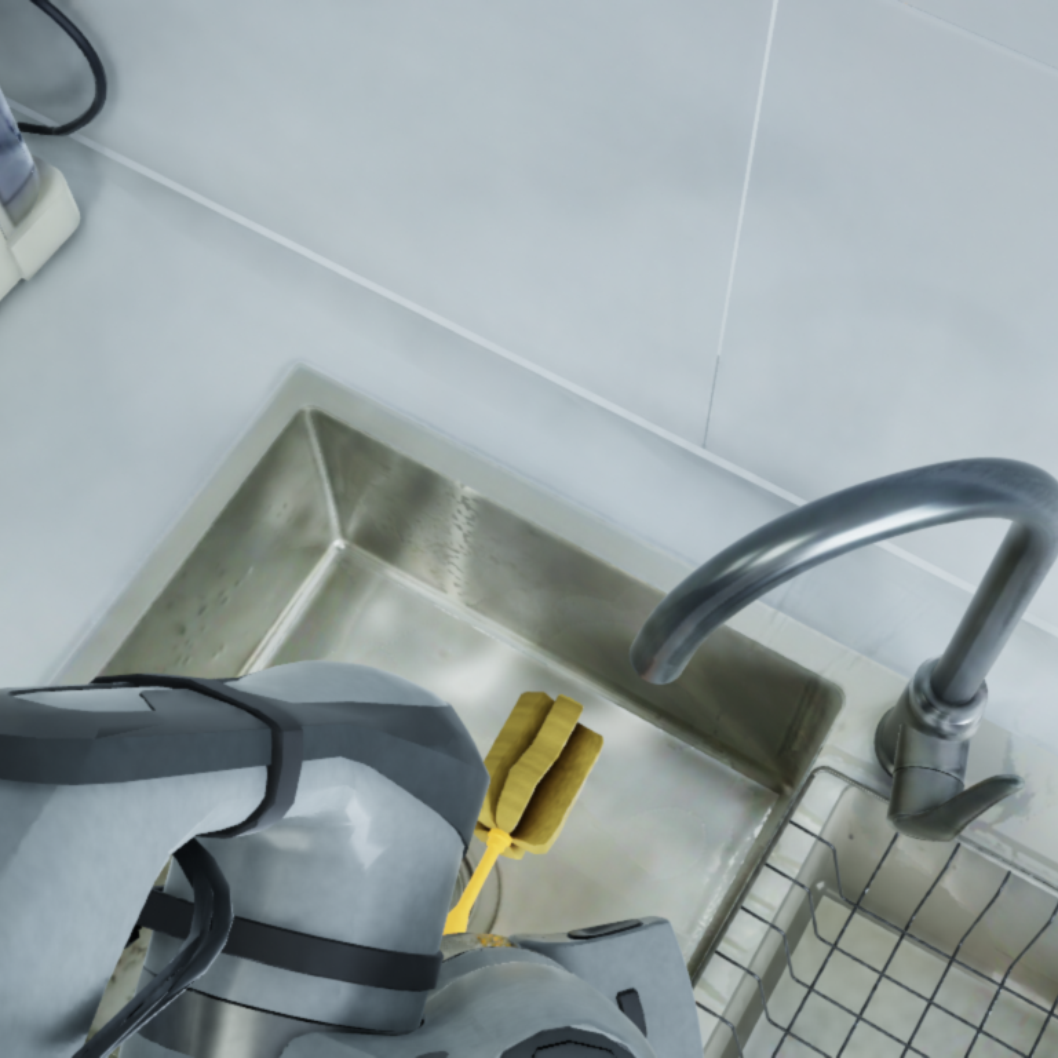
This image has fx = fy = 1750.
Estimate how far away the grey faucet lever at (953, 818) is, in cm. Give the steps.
Real size: about 3.1 cm
Edges: (952, 840), (956, 779)
Size in pixels = sqrt((956 - 952)^2 + (840 - 779)^2) = 61 px
Distance = focal length * real size / size in pixels = 1750 * 3.1 / 61 = 88.9 cm
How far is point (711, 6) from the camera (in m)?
0.741
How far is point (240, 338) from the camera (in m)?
1.093
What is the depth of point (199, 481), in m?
1.048
